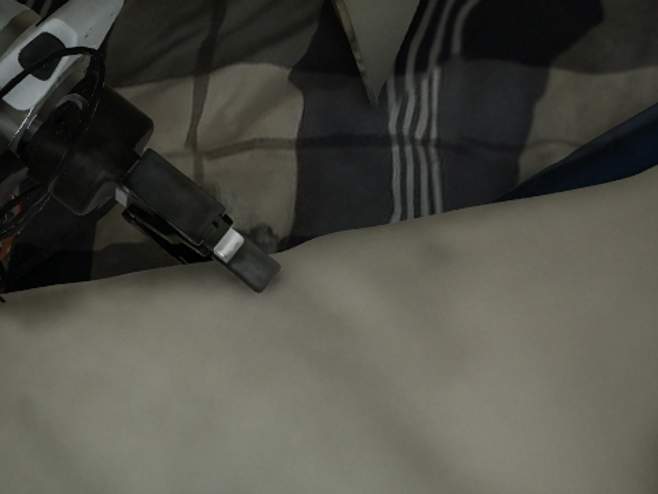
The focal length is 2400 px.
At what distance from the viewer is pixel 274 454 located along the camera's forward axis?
4.413 ft

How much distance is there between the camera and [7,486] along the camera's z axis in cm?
135.2

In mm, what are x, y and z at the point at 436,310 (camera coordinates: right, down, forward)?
(63, 37, 1399)

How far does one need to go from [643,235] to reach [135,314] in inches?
12.17

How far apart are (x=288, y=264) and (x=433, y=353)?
114 mm

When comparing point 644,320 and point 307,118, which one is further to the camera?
point 307,118

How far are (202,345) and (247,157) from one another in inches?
11.05

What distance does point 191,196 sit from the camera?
139.5 cm

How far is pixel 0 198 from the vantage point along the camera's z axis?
57.36 inches

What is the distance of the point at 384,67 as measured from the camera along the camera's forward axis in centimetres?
165.6

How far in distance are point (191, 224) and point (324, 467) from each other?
0.166m

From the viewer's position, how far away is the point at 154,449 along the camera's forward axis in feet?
4.438

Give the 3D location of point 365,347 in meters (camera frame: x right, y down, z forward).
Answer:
(0.021, 0.058, 1.384)

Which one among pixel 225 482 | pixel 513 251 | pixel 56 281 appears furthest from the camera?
pixel 56 281

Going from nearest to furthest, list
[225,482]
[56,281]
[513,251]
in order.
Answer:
[225,482] < [513,251] < [56,281]

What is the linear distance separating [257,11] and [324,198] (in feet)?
0.557

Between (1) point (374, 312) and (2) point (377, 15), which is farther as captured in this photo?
(2) point (377, 15)

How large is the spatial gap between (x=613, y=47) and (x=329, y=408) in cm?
44.8

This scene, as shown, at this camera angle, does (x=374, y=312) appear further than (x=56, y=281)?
No

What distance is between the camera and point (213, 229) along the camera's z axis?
140.0 cm

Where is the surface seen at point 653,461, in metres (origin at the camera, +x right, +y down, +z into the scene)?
(0.181, 0.120, 1.340)

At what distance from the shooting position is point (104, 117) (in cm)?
143.6

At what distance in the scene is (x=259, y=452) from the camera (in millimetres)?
1347
